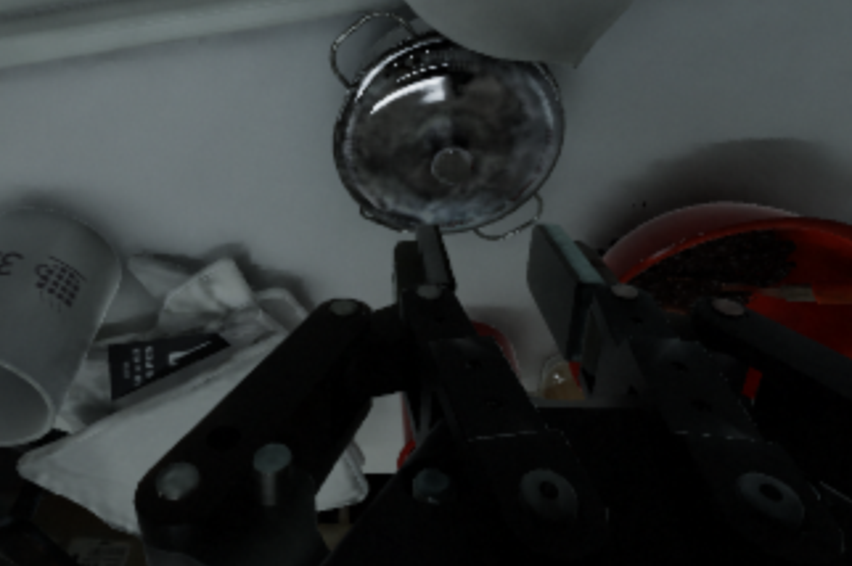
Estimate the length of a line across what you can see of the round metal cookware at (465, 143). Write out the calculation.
True span ~ 9.5 cm
Opposite edges: (341, 108), (550, 167)
Apparent span = sqrt((550 - 341)**2 + (167 - 108)**2) = 217 px
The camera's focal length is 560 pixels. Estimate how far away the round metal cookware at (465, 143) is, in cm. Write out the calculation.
Depth = focal length * true span / apparent span = 560 * 9.5 / 217 = 24.5 cm
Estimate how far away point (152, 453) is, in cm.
34.0
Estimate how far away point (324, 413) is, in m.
0.10
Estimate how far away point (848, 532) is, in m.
0.07
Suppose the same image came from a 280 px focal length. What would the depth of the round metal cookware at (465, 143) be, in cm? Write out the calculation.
Depth = focal length * true span / apparent span = 280 * 9.5 / 217 = 12.3 cm
